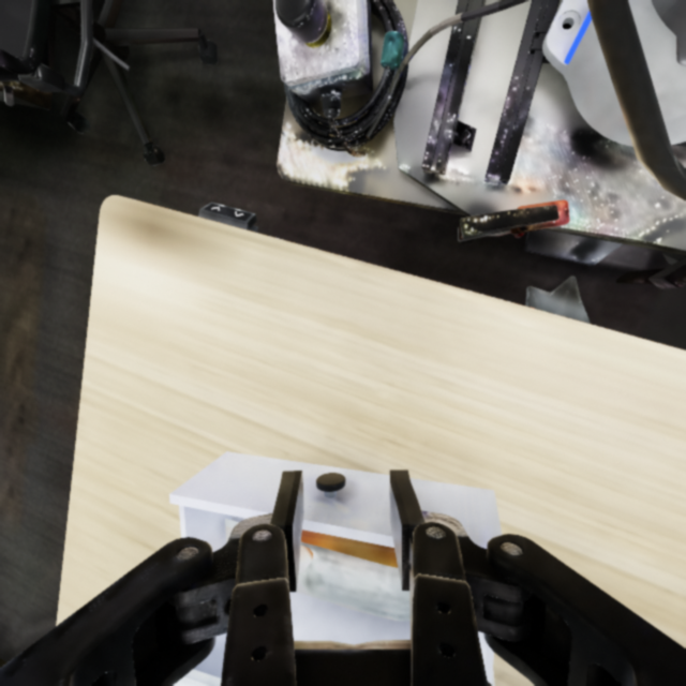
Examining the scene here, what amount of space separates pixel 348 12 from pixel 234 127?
1144mm

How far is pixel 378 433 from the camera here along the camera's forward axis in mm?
319

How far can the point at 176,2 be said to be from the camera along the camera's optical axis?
128.9 cm

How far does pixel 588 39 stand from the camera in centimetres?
27.8

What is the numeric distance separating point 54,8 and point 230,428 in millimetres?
1370

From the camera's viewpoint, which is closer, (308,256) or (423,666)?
(423,666)

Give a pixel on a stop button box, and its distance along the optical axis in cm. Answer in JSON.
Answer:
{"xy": [342, 28], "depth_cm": 32.5}

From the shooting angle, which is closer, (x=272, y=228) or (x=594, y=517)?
(x=594, y=517)

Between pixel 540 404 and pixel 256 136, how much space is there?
4.323ft

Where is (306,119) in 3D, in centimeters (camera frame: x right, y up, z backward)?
(-3.8, 23.0, -39.4)

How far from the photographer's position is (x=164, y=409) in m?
0.379

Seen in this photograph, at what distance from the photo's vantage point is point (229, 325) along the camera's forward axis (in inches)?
13.50

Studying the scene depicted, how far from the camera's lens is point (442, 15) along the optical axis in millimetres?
373

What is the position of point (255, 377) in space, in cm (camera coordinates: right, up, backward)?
(-7.9, -3.1, -34.4)

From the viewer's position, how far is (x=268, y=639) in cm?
6.8

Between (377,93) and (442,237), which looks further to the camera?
(442,237)

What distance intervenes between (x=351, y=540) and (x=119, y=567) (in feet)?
1.236

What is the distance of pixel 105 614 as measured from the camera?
0.078 meters
